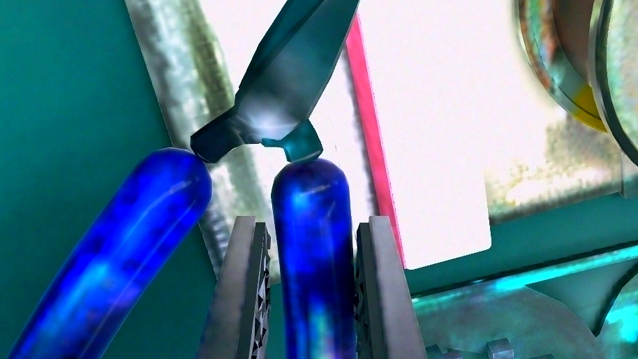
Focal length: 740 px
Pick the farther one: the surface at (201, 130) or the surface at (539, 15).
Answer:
That's the surface at (539, 15).
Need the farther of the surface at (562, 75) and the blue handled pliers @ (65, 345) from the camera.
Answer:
That's the surface at (562, 75).
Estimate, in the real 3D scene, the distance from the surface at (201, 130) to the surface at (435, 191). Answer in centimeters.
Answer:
About 9.5 cm, straight-line.
